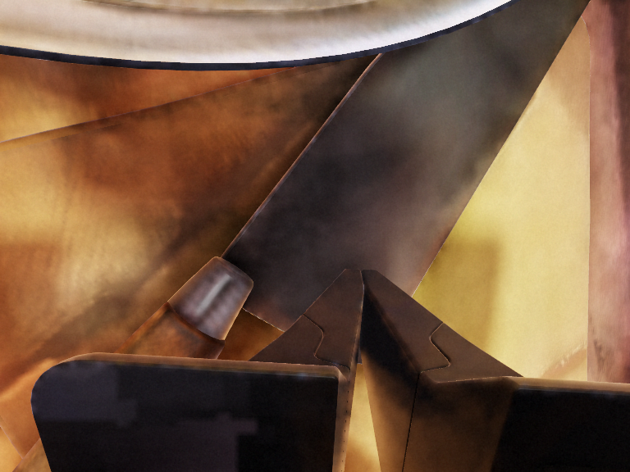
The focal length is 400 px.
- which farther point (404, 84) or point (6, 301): Point (404, 84)
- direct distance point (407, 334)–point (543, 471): 0.033m
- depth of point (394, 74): 0.127m
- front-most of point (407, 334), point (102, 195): Point (407, 334)
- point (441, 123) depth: 0.141m
